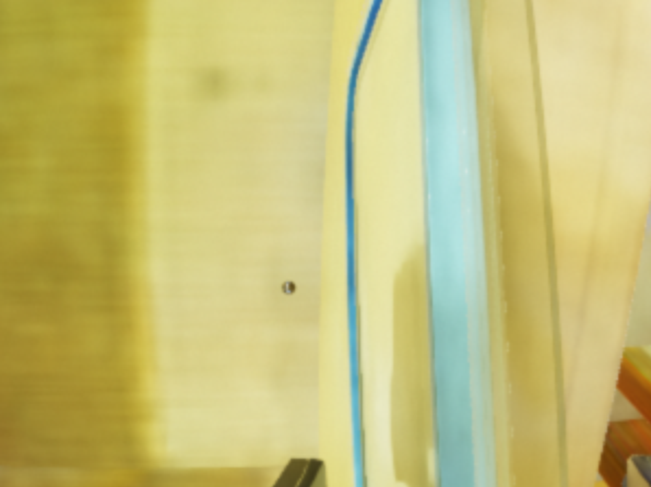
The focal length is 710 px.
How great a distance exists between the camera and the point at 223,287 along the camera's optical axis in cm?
44.9

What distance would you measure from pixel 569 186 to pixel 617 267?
0.02m

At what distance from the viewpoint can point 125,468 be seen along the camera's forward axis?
0.48 metres

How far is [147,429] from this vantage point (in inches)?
18.70

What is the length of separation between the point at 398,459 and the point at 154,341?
1.070ft

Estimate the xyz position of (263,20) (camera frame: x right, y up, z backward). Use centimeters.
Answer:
(-3.9, 12.9, -40.2)

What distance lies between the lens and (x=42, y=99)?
15.88 inches

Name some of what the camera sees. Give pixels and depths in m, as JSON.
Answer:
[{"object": "clear flat container lid", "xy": [418, 256], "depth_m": 0.139}]

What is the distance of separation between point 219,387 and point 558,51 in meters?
0.39

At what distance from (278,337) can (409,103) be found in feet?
1.09

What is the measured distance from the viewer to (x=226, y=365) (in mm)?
466

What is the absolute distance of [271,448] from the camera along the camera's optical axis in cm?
48.9

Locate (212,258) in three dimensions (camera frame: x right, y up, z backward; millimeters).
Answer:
(-70, -9, -443)

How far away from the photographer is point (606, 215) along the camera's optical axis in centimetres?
14.0

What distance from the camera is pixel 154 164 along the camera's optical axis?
1.385ft
